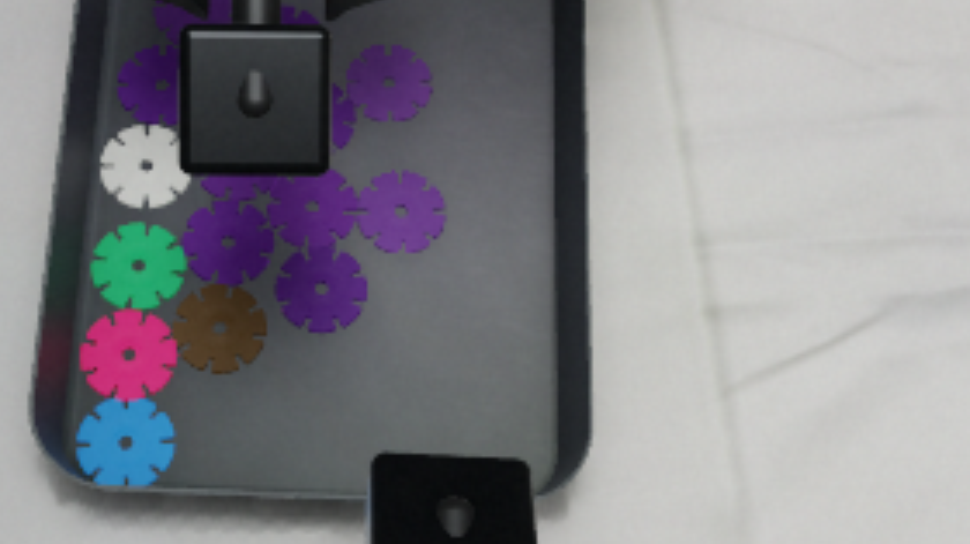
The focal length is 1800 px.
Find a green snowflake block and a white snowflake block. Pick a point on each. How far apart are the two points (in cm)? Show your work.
Green snowflake block: pixel (136, 237), depth ~ 64.0 cm
White snowflake block: pixel (150, 150), depth ~ 65.4 cm
Gap across the image ~ 3.1 cm
Depth gap = 65.4 - 64.0 = 1.4 cm
Total distance = sqrt(gap across the image**2 + depth gap**2) = sqrt(3.1**2 + 1.4**2) = 3.4 cm
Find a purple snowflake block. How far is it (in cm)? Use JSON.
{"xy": [379, 98], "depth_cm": 67.6}
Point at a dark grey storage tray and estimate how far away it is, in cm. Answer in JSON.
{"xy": [469, 310], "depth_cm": 64.8}
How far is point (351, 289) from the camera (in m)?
0.643
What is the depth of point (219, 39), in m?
0.492
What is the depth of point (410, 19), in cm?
69.4
